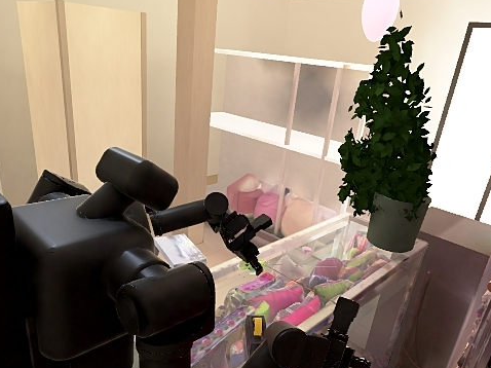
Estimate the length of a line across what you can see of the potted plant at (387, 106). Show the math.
True size ≈ 93.2 cm
Opposite edges: (387, 28), (387, 250)
Size in the image = 250 - 28 = 222 px
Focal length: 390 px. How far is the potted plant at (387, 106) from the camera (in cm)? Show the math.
Distance from the camera = focal length · true size / size in the image = 390 · 93.2 / 222 = 163.7 cm
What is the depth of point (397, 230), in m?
1.697
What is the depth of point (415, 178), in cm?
160.3
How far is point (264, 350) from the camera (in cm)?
76.0
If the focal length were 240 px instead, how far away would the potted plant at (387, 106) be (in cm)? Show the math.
Distance from the camera = focal length · true size / size in the image = 240 · 93.2 / 222 = 100.8 cm
